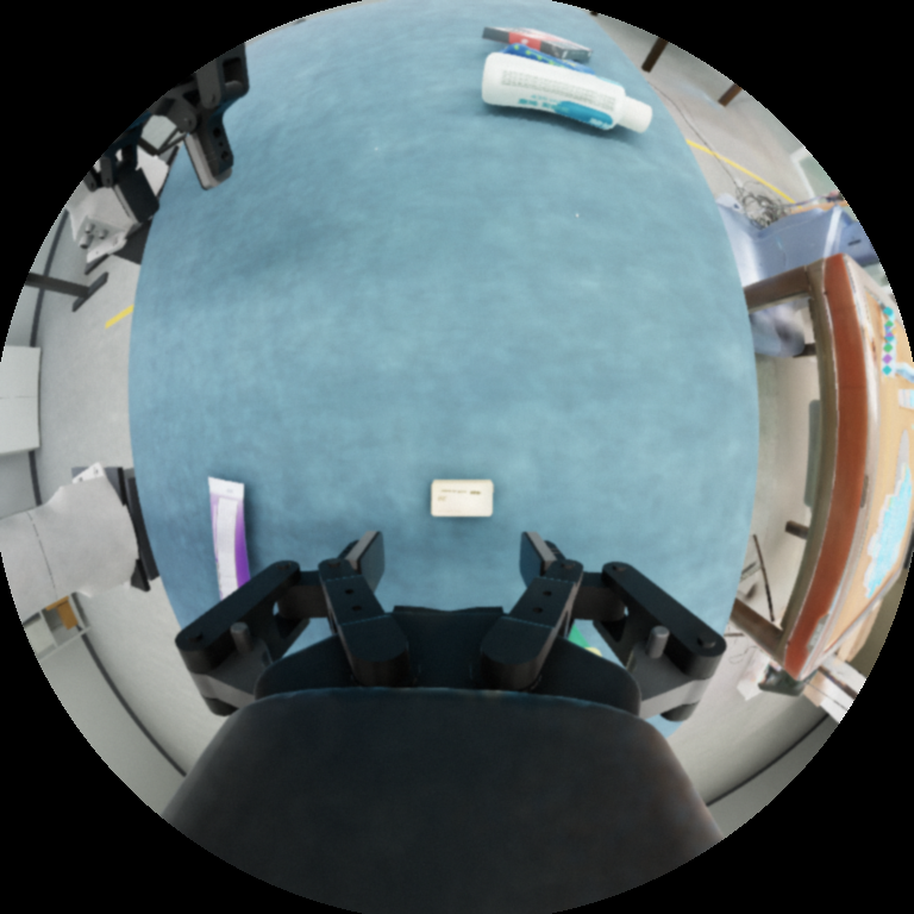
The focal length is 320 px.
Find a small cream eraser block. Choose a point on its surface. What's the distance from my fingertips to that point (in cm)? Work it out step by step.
Where the fingertips would meet: pixel (451, 551), depth ≈ 15.1 cm
Small cream eraser block: pixel (471, 500), depth ≈ 22.6 cm
Ahead = object depth − fingertip depth = 22.6 − 15.1 = 7.5 cm
Right of the fingertips ≈ 1.3 cm
Down from the fingertips ≈ -1.5 cm
Distance = √(ahead² + right² + down²) = √(7.5² + 1.3² + (-1.5)²) = 7.8 cm
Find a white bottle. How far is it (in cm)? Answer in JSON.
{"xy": [533, 100], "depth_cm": 16.3}
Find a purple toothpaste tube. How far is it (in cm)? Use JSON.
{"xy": [232, 520], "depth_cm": 22.6}
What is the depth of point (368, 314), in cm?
22.4
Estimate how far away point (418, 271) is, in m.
0.219
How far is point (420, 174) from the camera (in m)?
0.205
